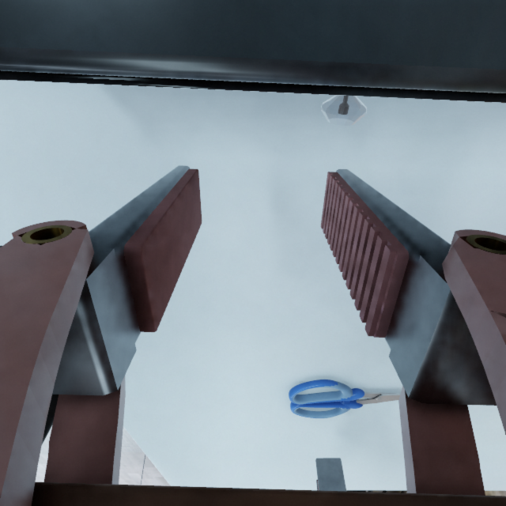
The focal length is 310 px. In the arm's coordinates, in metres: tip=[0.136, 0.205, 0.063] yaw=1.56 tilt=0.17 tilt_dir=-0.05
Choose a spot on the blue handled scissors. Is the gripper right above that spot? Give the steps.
Blue handled scissors: at (345, 398)
Spot straight below the gripper: (262, 132)
Gap right in the picture ≈ 0.093 m
Gap up in the picture ≈ -0.255 m
Picture right, in the arm's axes = (cos(yaw), sin(yaw)) = (cos(1.56), sin(1.56)) = (0.011, 1.000)
Picture up, in the arm's axes = (-sin(yaw), cos(yaw)) = (-1.000, 0.011)
Move = gap right × picture right + gap up × picture up = 0.093 × (0.011, 1.000) + (-0.255) × (-1.000, 0.011) = (0.256, 0.090) m
Target = tip + move = (0.136, 0.205) + (0.256, 0.090) = (0.392, 0.295) m
Distance to move = √(0.256² + 0.090²) = 0.271 m
Lined up (within 0.02 m)? 0.271 ≥ 0.02, so no
